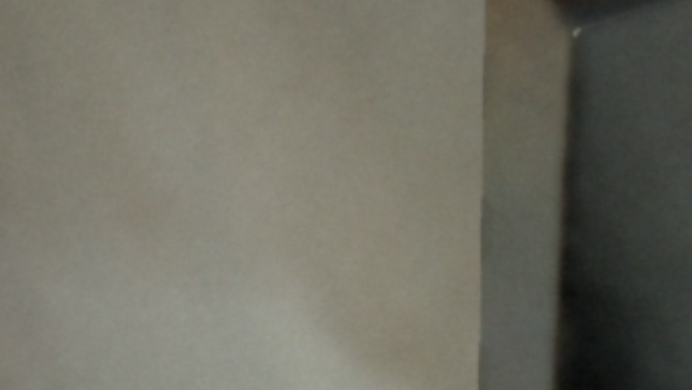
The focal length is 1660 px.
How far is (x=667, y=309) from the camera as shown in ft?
0.44

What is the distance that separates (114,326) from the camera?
517mm

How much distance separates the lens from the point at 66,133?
19.40 inches

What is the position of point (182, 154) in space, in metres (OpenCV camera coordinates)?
(-0.039, -0.010, 0.405)

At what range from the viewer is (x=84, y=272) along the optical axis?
1.732 feet

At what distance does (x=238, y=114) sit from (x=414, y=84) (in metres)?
0.09

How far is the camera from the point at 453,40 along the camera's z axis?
0.872 ft

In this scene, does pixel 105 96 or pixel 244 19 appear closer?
pixel 244 19

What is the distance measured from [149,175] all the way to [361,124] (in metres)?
0.14

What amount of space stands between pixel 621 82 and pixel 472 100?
149 mm

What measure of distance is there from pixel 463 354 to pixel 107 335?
24.7cm

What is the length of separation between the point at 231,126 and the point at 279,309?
44 millimetres

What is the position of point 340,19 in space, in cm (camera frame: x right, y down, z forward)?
(-0.1, -3.2, 30.1)

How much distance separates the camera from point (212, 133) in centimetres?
38.1

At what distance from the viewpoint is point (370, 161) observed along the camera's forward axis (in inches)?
12.19

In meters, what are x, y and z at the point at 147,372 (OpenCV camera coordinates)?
(-0.059, 0.053, 0.501)

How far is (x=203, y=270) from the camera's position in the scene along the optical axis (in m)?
0.42

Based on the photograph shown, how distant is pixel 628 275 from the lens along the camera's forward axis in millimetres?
130

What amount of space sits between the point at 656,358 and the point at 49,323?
1.568 ft
